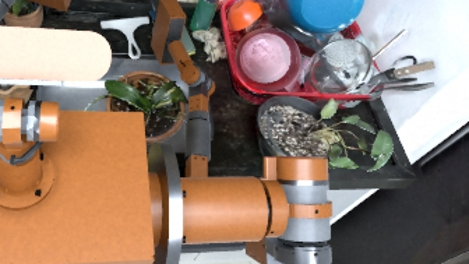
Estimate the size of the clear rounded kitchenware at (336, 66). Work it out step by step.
True size ≈ 20.0 cm
Opposite edges: (305, 66), (374, 66)
Size in the image = 374 − 305 = 69 px
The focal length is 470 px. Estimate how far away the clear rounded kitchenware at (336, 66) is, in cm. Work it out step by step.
Distance from the camera = focal length × true size ÷ size in the image = 470 × 20.0 ÷ 69 = 136.2 cm
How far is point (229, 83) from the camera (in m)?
1.366
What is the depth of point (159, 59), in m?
1.251
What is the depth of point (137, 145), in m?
0.531
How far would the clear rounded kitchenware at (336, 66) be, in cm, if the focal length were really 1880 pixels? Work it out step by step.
Distance from the camera = focal length × true size ÷ size in the image = 1880 × 20.0 ÷ 69 = 544.9 cm
